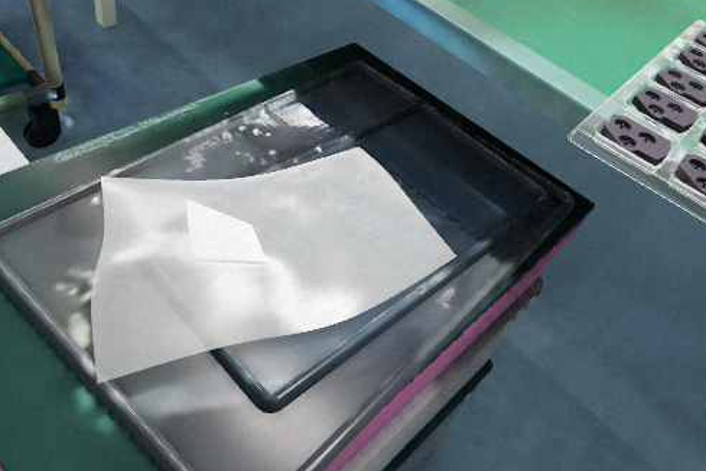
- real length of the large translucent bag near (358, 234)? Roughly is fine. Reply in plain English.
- The longest visible dimension of the large translucent bag near (358, 234) is 28 centimetres.
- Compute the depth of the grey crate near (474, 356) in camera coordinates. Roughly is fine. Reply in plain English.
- The camera is separated from the grey crate near (474, 356) by 67 centimetres.
